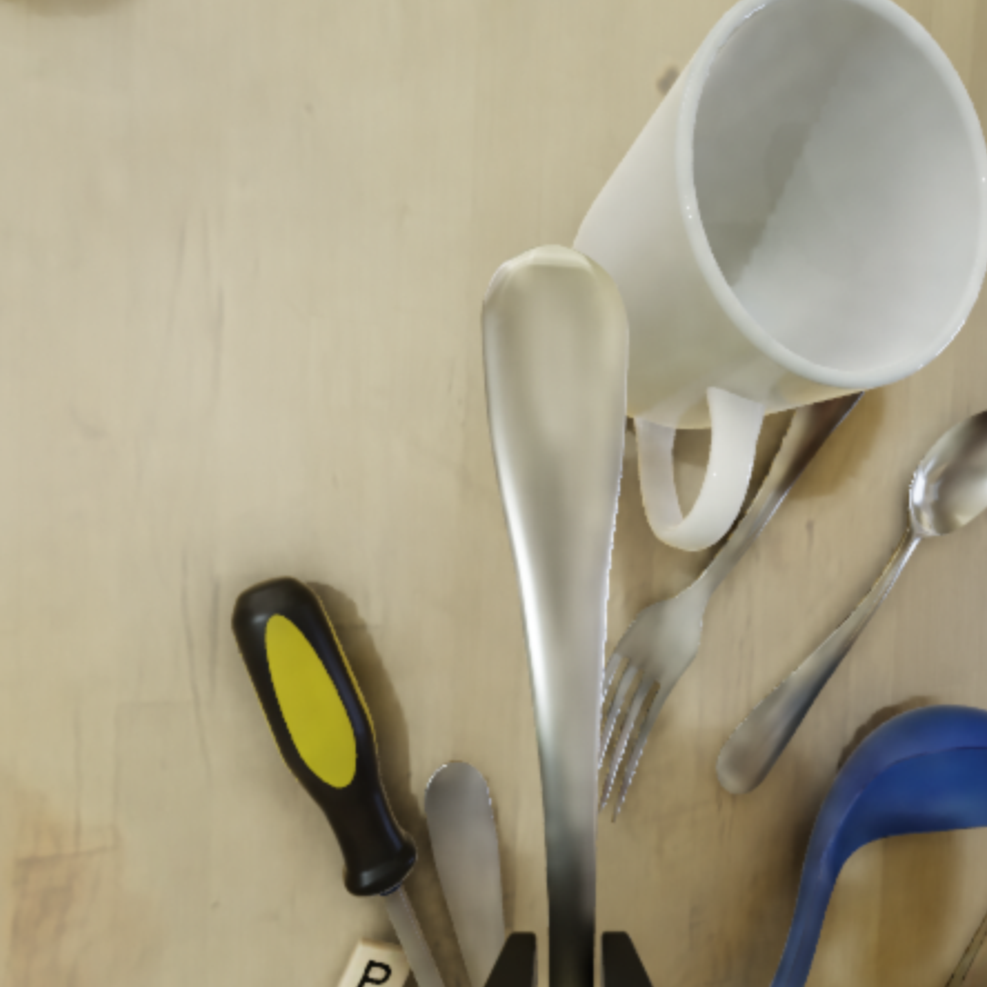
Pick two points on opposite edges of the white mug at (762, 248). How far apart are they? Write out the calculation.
Real span ~ 7.3 cm
Endpoints: (651, 116), (878, 386)
Apparent span = sqrt((878 - 651)**2 + (386 - 116)**2) = 353 px
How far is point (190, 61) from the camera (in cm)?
17.9
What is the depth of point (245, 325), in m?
0.186
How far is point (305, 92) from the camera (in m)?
0.189
